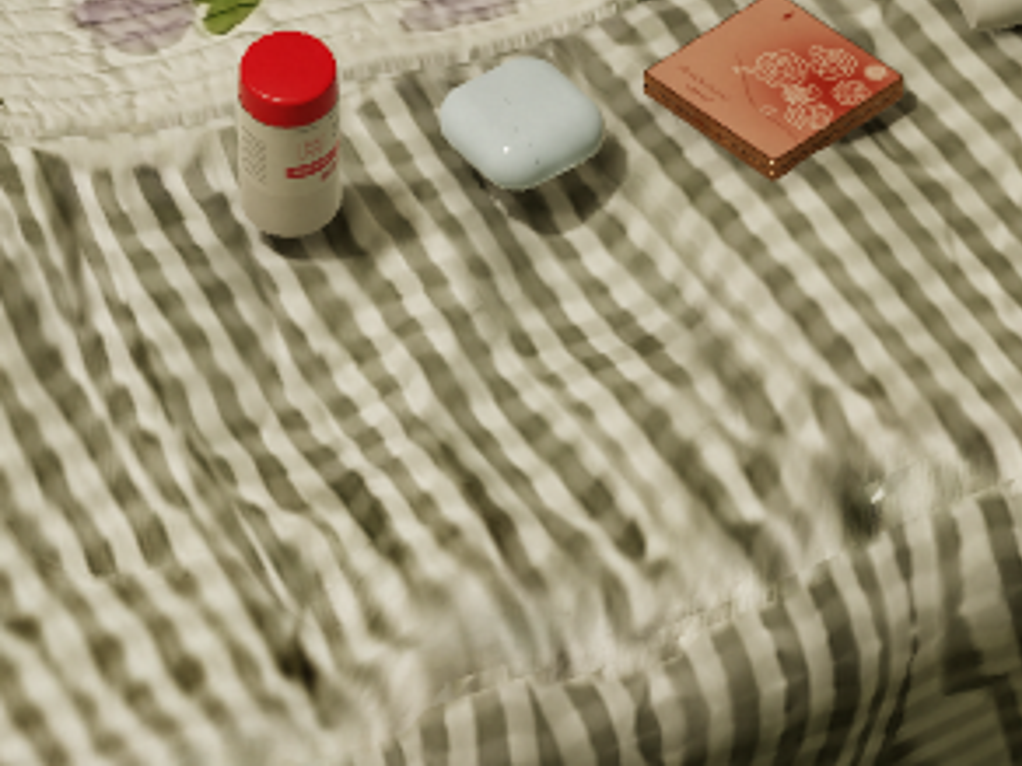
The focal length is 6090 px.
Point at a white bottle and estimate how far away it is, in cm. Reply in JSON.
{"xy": [278, 159], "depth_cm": 215.2}
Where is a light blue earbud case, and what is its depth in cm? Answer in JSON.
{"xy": [502, 138], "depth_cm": 219.9}
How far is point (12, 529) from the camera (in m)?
2.081
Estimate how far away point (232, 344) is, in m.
2.164
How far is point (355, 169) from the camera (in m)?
2.230
